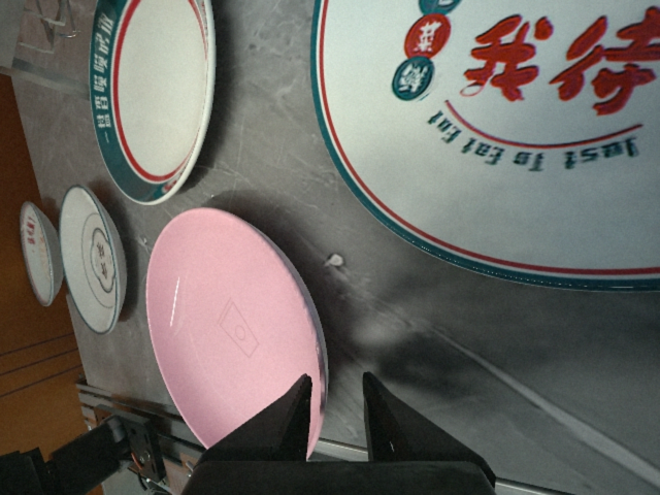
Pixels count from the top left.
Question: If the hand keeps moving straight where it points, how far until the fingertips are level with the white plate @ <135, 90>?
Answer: 119 mm

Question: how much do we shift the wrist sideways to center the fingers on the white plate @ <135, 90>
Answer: left 193 mm

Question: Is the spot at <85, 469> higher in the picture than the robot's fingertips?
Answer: no

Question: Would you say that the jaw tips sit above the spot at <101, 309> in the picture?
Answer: no

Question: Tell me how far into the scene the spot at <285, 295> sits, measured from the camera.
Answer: 163 mm

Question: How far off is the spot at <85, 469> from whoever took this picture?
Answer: 272 mm

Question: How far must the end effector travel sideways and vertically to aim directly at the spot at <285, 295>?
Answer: left 35 mm, up 42 mm

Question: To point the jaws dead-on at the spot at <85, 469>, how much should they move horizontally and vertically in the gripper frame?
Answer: left 289 mm, down 194 mm

